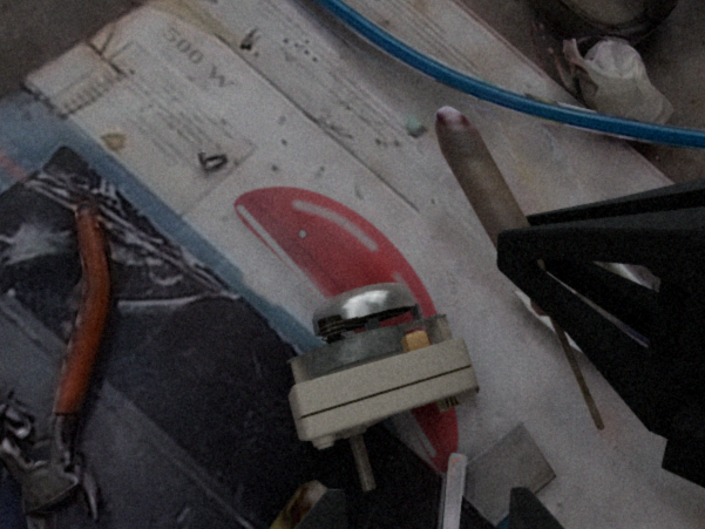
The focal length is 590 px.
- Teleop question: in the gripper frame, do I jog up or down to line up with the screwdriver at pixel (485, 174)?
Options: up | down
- up
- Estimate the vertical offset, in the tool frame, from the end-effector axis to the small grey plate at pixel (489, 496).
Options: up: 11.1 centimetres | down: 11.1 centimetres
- down: 11.1 centimetres
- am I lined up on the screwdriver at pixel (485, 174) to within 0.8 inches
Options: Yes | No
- No
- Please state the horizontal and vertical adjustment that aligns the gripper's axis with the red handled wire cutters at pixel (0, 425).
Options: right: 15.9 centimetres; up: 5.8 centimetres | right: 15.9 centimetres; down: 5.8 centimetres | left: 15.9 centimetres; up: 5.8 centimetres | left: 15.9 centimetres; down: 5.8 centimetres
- left: 15.9 centimetres; down: 5.8 centimetres
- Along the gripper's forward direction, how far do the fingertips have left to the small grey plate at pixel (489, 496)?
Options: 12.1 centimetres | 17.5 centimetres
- 12.1 centimetres
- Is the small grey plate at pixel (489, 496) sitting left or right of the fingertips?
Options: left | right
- right
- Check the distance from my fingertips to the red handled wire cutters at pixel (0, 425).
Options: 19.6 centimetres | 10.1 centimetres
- 19.6 centimetres
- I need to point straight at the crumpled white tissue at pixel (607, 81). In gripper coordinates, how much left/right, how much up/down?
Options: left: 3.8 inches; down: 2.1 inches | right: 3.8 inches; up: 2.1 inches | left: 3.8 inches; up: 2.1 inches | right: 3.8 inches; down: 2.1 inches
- right: 3.8 inches; up: 2.1 inches
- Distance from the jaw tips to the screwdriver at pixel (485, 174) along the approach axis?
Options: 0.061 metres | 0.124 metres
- 0.124 metres
